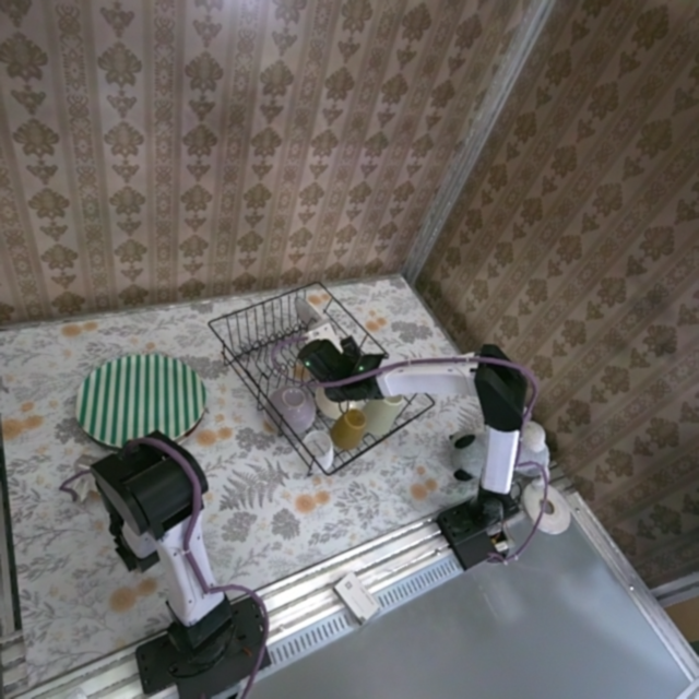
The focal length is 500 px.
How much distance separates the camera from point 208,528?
3.085ft

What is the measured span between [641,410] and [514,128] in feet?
2.363

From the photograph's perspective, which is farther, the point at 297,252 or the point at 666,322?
the point at 297,252

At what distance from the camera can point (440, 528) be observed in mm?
1069

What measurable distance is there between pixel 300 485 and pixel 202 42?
85.4cm

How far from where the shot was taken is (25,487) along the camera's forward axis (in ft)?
2.943

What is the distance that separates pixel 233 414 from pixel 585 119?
39.17 inches

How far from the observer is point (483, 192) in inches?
52.40

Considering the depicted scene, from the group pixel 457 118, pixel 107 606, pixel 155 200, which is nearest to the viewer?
pixel 107 606

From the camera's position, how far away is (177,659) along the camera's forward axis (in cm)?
77.5

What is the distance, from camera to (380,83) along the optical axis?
3.513 ft

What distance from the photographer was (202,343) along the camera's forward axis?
47.71 inches

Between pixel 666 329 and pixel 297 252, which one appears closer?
pixel 666 329

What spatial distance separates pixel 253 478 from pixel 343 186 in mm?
741

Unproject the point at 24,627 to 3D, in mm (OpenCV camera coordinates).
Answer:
(-505, 432, 770)

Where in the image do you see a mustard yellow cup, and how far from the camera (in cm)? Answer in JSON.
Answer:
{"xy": [353, 419], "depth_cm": 106.3}

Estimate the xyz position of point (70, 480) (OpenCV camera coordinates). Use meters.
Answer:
(-0.451, 0.211, 0.801)

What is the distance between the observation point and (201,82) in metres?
0.906

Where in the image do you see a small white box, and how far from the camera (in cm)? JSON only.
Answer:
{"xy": [353, 585], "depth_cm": 92.7}
